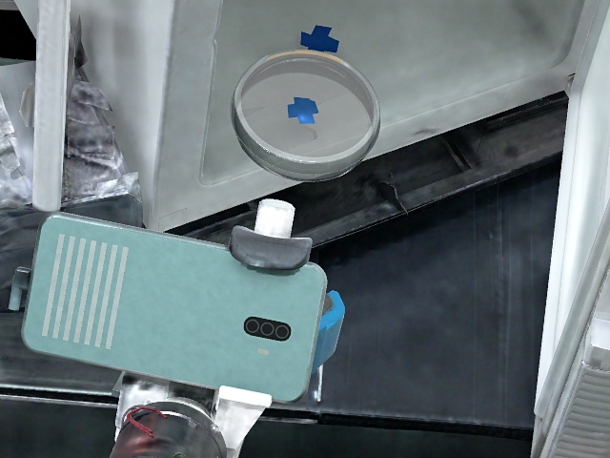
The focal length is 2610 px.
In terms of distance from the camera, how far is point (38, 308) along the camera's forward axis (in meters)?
1.345

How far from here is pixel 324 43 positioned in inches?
66.94

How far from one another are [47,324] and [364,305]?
0.369 m

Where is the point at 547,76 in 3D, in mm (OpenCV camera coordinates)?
(160, -100, 1725)

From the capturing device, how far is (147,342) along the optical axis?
4.403 feet

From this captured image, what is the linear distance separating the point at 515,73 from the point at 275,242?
42.6 cm

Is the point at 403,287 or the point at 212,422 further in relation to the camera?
the point at 403,287

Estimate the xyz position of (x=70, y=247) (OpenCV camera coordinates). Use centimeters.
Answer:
(-12.0, 1.0, 133.8)

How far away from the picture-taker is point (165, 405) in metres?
1.334

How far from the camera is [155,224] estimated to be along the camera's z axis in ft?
5.335

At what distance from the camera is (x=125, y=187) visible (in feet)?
5.140

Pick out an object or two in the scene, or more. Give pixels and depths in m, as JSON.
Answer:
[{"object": "clear petri dish", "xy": [334, 99], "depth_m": 1.646}]

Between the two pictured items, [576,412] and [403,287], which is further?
[403,287]

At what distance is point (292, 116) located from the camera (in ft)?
5.357

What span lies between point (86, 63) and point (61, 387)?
20.4 cm

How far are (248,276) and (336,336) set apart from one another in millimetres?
183

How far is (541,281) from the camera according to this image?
1.697m

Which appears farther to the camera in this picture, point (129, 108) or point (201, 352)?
point (129, 108)
